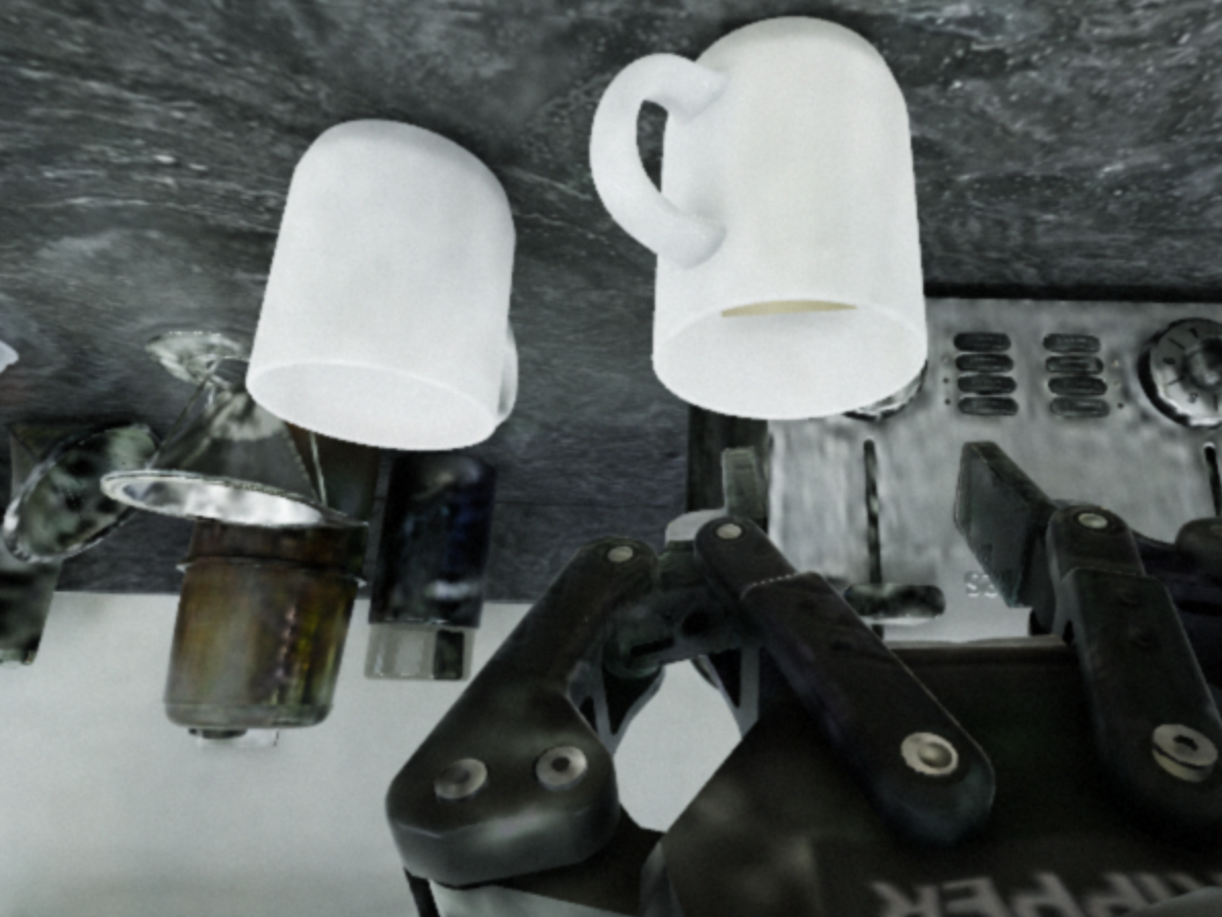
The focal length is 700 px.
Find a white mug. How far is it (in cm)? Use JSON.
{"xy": [428, 338], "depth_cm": 21.5}
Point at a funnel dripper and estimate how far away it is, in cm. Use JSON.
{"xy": [230, 439], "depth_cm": 38.0}
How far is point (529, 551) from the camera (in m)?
0.682
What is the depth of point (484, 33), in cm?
20.2
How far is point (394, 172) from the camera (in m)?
0.222
